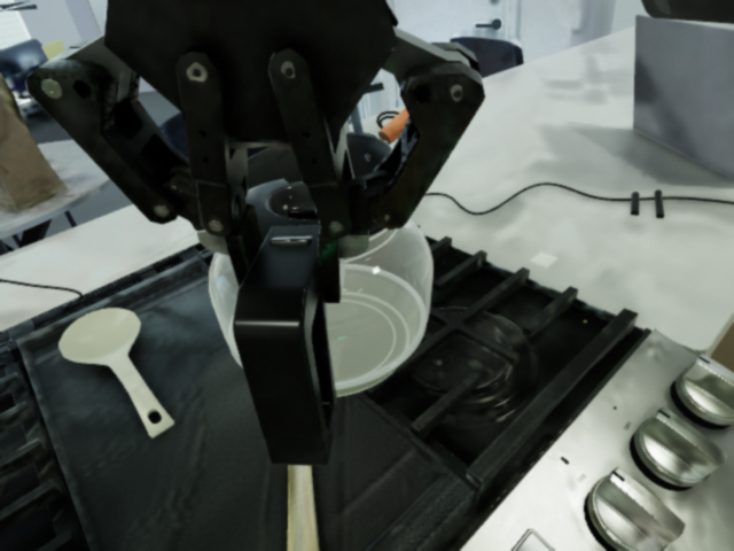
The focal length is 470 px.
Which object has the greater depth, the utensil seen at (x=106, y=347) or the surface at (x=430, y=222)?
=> The surface at (x=430, y=222).
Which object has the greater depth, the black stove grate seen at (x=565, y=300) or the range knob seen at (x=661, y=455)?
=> The black stove grate.
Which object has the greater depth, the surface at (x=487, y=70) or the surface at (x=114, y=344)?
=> The surface at (x=487, y=70).
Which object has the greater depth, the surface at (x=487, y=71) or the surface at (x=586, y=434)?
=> The surface at (x=487, y=71).
